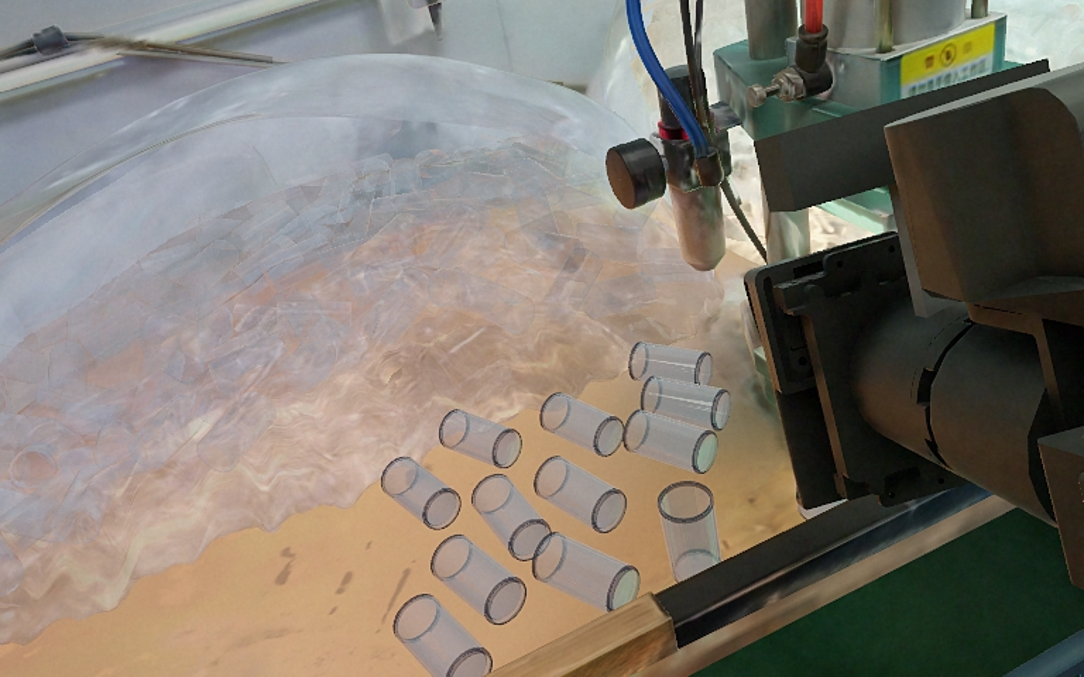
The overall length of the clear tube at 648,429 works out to 2.4 inches.
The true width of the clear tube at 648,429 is 1.1 inches.
